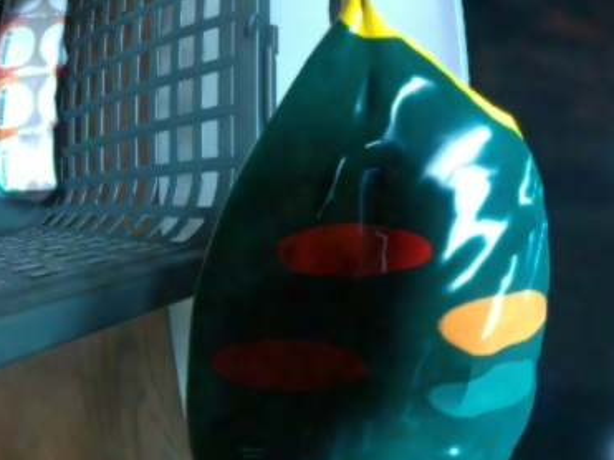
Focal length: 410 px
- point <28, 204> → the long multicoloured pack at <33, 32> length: 16.3 cm
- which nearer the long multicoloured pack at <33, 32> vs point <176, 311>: the long multicoloured pack at <33, 32>
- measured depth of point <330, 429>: 4.2 cm
